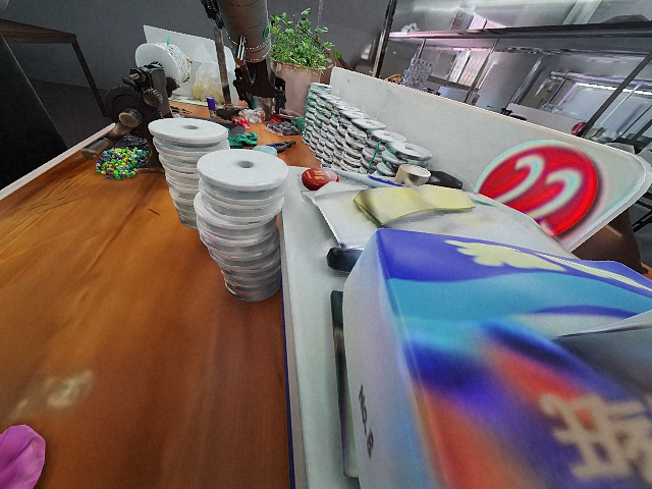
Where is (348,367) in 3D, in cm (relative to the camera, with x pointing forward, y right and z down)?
(8.5, 0.9, 5.0)

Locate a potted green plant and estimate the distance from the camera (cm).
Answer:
(296,67), 69.9 cm

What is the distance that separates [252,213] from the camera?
0.555ft

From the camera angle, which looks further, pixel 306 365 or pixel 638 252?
pixel 638 252

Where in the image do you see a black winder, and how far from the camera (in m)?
(155, 88), 0.345 m

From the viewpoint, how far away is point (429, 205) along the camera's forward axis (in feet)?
0.563

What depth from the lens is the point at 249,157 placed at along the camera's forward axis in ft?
0.592

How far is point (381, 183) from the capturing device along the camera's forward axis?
9.83 inches

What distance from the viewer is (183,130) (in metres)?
0.202

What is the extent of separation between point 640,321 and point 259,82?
18.58 inches

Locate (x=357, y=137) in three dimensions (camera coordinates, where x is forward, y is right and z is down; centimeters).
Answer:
(39.7, 5.8, -20.2)

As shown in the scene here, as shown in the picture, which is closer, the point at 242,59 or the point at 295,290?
the point at 295,290

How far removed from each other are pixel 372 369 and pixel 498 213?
0.207 m

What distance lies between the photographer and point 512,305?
0.201ft

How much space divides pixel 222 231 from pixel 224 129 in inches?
4.92

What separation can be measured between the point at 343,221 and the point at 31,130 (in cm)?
66.1

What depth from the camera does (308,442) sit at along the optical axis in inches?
3.05

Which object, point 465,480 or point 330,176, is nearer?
point 465,480

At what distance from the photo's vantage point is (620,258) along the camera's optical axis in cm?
43.1
